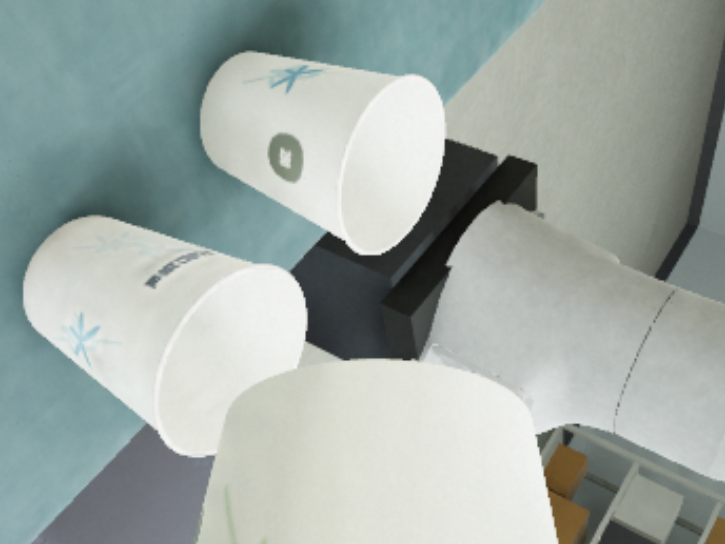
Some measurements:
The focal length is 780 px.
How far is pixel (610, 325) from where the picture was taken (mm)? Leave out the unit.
485
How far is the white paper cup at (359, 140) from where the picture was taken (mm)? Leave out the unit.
356
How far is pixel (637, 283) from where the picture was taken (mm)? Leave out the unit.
503
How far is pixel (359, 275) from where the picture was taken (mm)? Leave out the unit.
539
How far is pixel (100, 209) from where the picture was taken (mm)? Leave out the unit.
309
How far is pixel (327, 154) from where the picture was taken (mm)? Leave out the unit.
289
